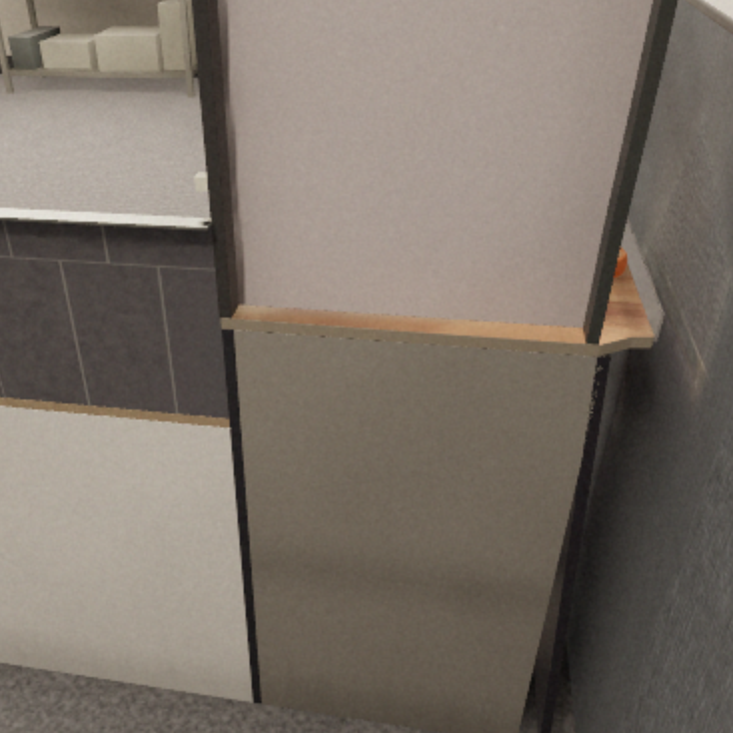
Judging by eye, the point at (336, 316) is 768 millimeters from the camera.
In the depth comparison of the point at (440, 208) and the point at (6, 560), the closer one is the point at (440, 208).
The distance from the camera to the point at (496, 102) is 666 millimeters.
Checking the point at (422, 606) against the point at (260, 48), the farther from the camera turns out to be the point at (422, 606).
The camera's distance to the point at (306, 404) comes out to 801 millimeters.
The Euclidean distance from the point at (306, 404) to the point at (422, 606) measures 302 millimeters.
